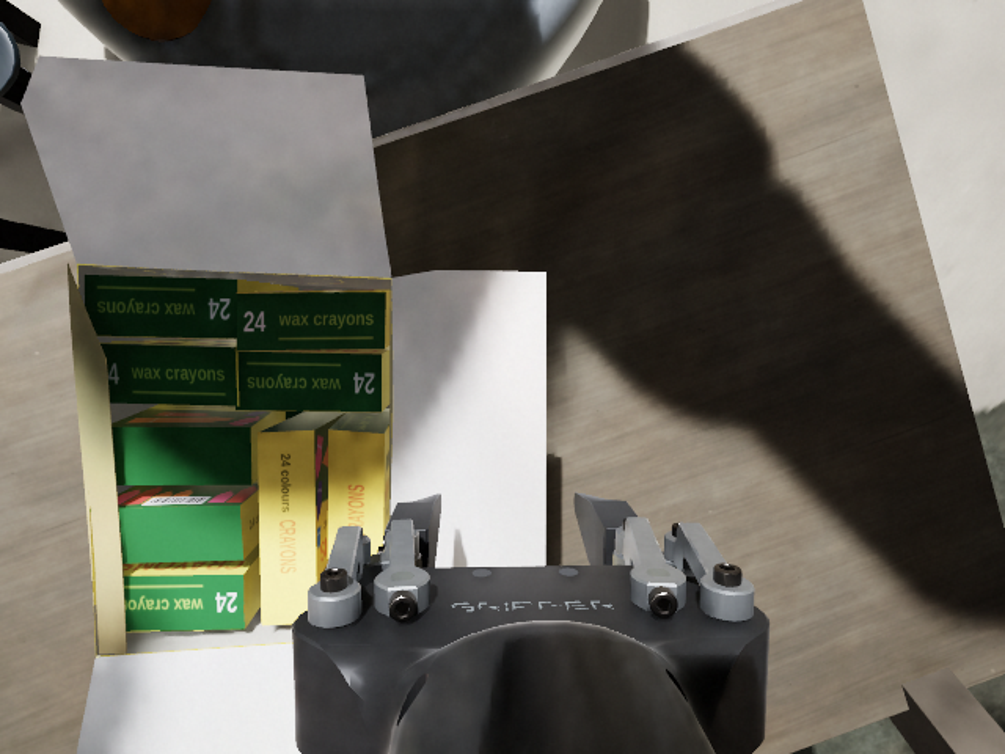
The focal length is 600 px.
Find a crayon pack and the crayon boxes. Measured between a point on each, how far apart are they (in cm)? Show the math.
Crayon pack: pixel (211, 318), depth ≈ 28.0 cm
Crayon boxes: pixel (316, 332), depth ≈ 27.9 cm
Difference in the image plane ≈ 5.0 cm
Depth difference = 28.0 − 27.9 = 0.1 cm
Total distance = √(difference in the image plane² + depth difference²) = √(5.0² + 0.1²) = 5.0 cm
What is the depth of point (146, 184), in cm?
25.5
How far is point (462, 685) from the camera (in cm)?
8.1
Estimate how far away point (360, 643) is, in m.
0.108
